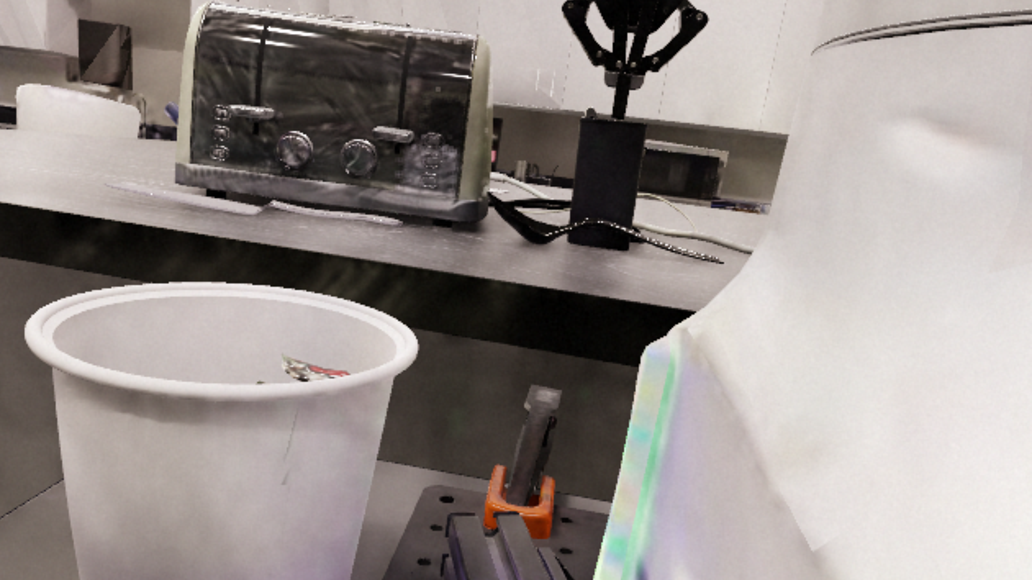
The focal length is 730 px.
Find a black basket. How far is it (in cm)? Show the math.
Pixel: (606, 182)
Edge pixels: (605, 219), (615, 119)
Size in pixels = √((615 - 605)² + (219 - 119)²) = 100 px
True size ≈ 8.6 cm
Distance = focal length × true size / size in pixels = 730 × 8.6 / 100 = 62.8 cm
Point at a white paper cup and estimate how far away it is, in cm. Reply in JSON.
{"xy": [166, 534], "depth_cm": 15.4}
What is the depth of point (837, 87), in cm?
12.0
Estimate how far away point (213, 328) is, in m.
0.22
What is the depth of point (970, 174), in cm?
9.5
